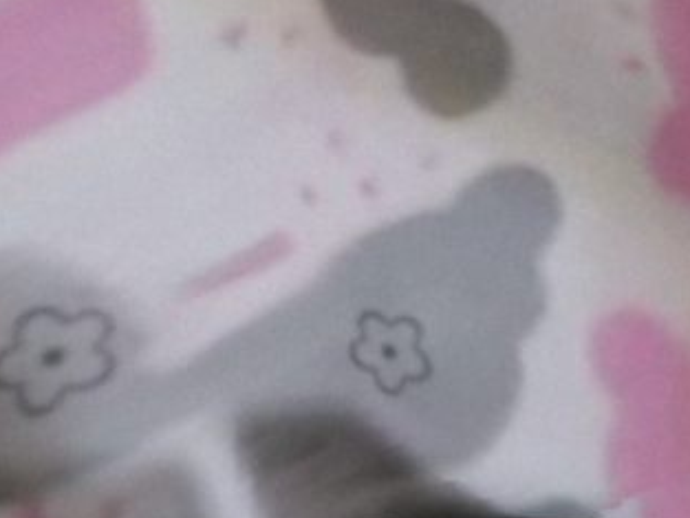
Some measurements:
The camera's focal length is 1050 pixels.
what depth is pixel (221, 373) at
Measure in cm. Its depth is about 16.5cm.
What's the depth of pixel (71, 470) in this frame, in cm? Roughly 15.5cm.
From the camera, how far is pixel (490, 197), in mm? Pixel (490, 197) sits about 173mm away.
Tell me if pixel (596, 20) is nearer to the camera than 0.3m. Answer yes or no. Yes
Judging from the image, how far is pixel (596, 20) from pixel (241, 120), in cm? Roughly 6.1cm.
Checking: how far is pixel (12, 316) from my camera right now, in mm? Roughly 161mm.
